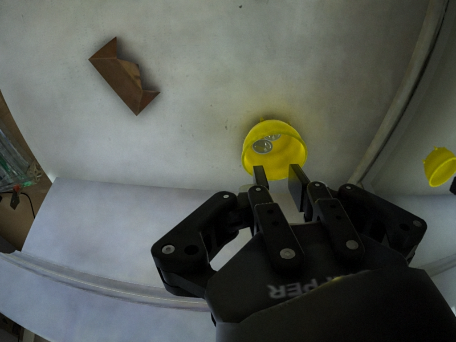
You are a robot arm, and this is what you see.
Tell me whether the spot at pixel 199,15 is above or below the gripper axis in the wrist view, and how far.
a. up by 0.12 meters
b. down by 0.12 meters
a
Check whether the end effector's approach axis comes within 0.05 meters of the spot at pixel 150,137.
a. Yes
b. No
b
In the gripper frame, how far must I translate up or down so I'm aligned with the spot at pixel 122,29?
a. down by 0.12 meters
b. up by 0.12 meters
b
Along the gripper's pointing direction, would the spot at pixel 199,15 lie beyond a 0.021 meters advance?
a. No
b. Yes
a
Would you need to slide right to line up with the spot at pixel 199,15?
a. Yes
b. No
b
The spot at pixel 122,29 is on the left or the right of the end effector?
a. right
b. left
b
